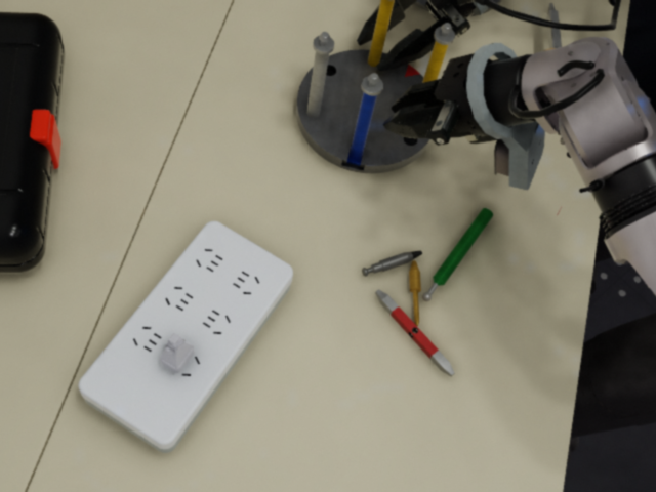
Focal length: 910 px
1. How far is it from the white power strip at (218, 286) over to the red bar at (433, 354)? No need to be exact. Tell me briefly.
Approximately 19 centimeters.
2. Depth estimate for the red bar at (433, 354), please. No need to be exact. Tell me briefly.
Estimated at 75 centimeters.
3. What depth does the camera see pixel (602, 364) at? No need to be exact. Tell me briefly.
96 centimeters, roughly.
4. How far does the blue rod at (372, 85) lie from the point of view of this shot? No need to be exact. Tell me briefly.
Around 74 centimeters.
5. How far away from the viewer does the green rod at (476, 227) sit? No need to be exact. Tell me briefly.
81 centimeters, roughly.
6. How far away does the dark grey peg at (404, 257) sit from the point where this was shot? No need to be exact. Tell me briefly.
The dark grey peg at (404, 257) sits about 79 centimeters away.
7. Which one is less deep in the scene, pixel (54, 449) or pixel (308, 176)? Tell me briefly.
Pixel (54, 449) is closest.
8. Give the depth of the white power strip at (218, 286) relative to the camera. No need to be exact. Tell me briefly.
Its depth is about 74 centimeters.
